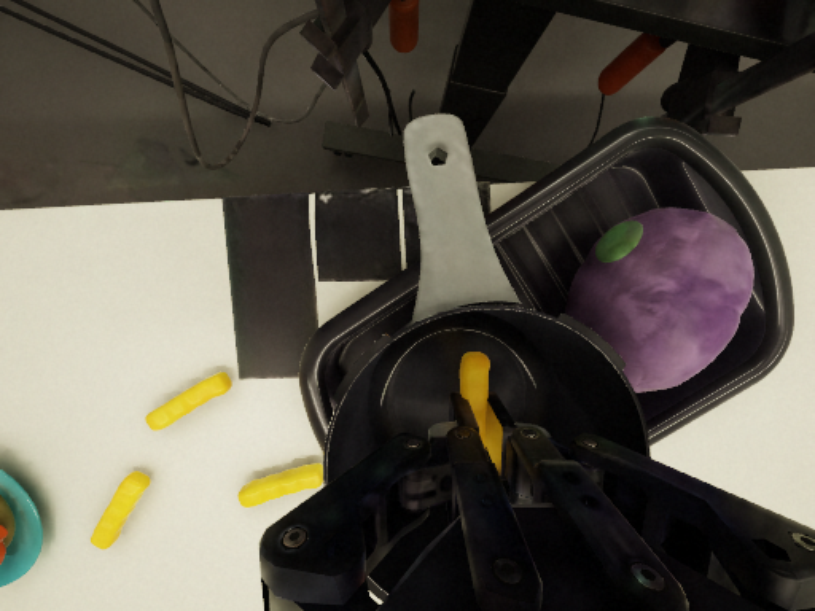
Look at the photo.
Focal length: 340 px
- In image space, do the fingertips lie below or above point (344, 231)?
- below
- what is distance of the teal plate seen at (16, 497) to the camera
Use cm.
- 20.6 cm
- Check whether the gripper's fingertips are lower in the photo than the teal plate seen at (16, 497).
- no
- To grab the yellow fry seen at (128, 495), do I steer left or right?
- left
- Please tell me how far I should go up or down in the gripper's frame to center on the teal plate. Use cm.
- down: 6.9 cm
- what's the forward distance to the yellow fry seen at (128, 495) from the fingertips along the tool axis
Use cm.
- 2.8 cm
